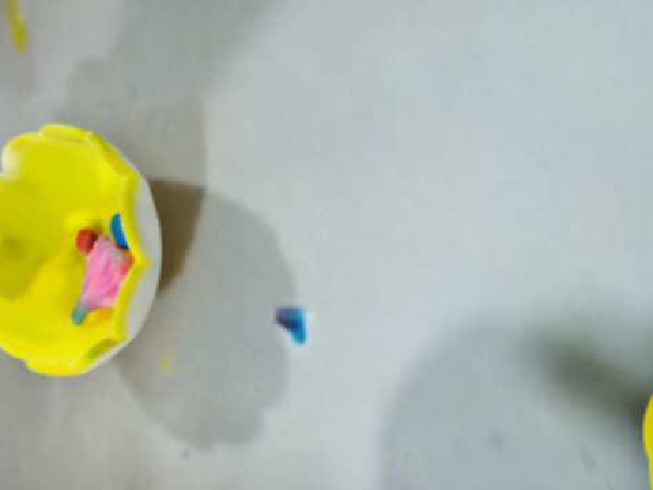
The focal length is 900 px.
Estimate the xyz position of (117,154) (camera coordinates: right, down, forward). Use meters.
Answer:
(-0.045, -0.019, 0.193)

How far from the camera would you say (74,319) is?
21.6 centimetres

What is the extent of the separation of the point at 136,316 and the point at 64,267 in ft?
0.134

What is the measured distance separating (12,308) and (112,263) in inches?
1.15

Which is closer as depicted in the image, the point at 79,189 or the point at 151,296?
the point at 151,296

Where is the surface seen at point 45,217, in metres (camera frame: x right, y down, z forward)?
(-0.070, -0.007, 0.226)

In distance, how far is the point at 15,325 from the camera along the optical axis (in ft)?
0.711

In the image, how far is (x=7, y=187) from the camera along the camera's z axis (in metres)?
0.220

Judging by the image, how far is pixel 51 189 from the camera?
0.224 metres

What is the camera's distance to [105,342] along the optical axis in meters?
0.194

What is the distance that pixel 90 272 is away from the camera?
0.216 meters

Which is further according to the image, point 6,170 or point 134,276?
point 6,170

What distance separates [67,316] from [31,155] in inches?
1.56

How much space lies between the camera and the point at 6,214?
223 millimetres

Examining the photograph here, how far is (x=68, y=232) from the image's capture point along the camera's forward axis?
0.743 feet

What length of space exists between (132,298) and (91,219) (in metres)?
0.040

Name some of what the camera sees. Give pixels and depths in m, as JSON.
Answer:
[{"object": "scalloped bowl", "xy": [33, 245], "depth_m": 0.227}]
